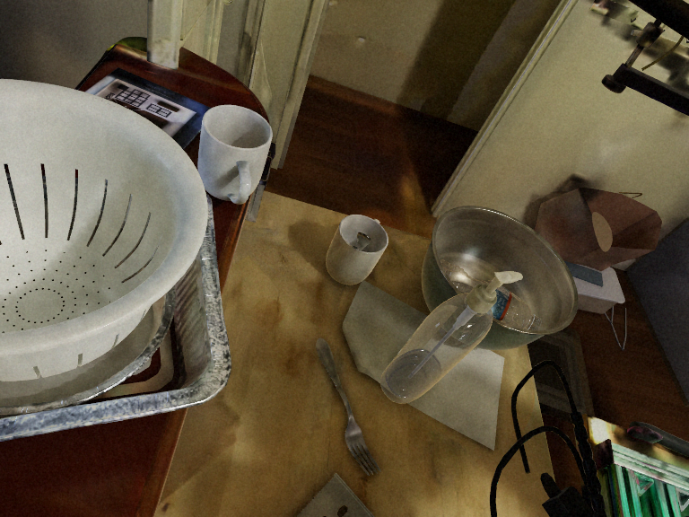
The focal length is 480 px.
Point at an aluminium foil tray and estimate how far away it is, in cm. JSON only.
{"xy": [192, 320], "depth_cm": 47.1}
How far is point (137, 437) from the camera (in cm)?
42.1
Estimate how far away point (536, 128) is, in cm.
211.8
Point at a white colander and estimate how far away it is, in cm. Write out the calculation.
Location: (48, 312)
Edges: (104, 98), (104, 354)
Size in pixels = 354 − 98 = 256 px
Physical size ≈ 22.5 cm
Depth = focal length × physical size ÷ size in pixels = 480 × 22.5 ÷ 256 = 42.2 cm
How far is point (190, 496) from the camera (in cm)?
54.7
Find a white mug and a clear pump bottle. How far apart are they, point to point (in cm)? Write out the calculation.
White mug: pixel (226, 135), depth ≈ 62.8 cm
Clear pump bottle: pixel (398, 381), depth ≈ 66.5 cm
Gap across the image ≈ 40.0 cm
Depth gap = 66.5 − 62.8 = 3.7 cm
Straight-line distance = √(gap across the image² + depth gap²) = √(40.0² + 3.7²) = 40.2 cm
